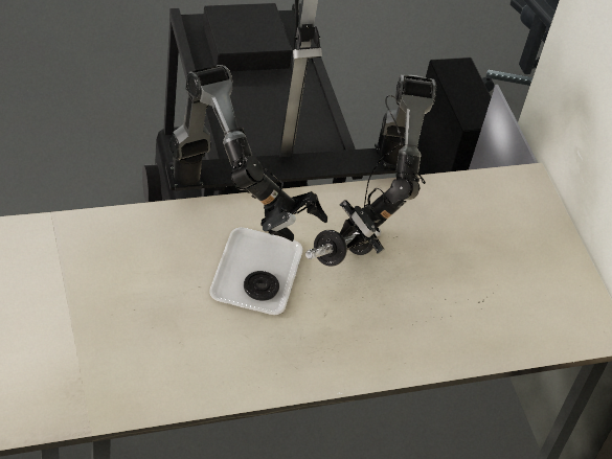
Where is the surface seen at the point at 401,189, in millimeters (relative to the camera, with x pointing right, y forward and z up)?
(240, 3032, 100)

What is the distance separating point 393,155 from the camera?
3392mm

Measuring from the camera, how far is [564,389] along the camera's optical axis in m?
3.578

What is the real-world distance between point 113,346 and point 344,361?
56.7 centimetres

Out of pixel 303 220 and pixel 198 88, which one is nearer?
pixel 198 88

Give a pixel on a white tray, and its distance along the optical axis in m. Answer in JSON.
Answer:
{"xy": [238, 259], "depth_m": 3.165}

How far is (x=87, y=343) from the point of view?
2.932 metres

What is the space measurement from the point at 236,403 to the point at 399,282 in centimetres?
58.6

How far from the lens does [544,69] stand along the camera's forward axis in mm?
3506

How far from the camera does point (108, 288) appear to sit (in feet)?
10.022

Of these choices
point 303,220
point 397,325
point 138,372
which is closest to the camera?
point 138,372

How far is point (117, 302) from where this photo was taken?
119.17 inches

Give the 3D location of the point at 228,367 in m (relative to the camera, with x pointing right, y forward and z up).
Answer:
(-0.188, 2.936, -0.335)

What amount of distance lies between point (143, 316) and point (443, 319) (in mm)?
767

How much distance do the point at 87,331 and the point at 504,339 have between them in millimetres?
1057

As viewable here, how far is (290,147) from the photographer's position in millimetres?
3387

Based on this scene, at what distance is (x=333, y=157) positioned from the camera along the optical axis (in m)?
3.432
